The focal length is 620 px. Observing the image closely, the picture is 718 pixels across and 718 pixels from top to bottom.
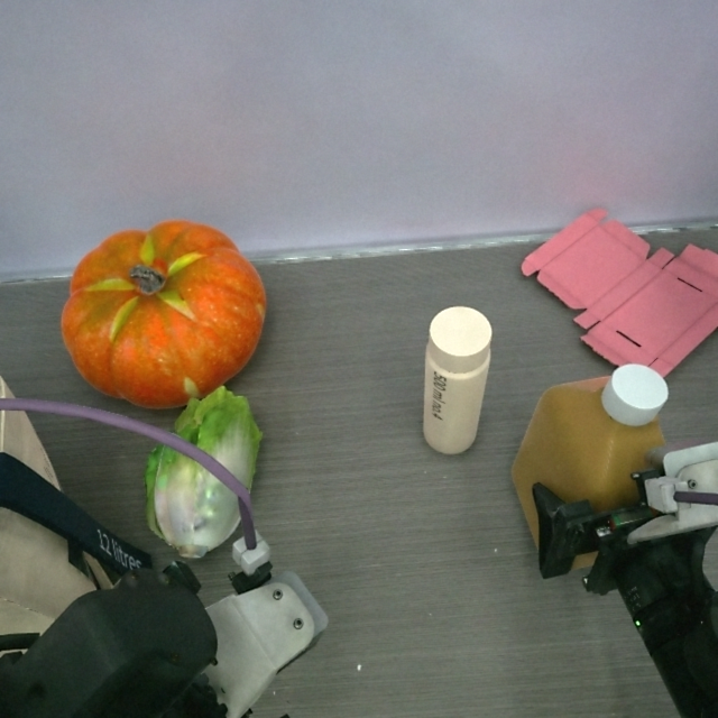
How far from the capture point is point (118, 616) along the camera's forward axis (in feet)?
0.845

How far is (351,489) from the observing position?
2.206ft

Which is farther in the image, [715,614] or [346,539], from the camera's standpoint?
[346,539]

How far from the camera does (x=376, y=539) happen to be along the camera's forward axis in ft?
2.102

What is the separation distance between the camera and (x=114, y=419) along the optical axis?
0.305 m

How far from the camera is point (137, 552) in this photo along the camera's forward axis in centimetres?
61.3

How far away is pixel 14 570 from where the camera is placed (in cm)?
42.7

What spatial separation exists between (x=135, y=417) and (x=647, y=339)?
624 millimetres

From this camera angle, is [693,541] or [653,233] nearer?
[693,541]

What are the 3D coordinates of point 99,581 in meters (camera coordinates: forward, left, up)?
(0.619, 0.261, -0.223)

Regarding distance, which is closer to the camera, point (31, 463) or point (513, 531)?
point (31, 463)

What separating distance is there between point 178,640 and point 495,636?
39.6 cm

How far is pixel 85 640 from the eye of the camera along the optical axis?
0.810 ft

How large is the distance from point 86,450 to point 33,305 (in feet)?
0.851

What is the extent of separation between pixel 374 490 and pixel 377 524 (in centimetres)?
3.7

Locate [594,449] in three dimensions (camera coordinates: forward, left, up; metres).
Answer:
(0.446, -0.170, -0.065)

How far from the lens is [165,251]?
70.2cm
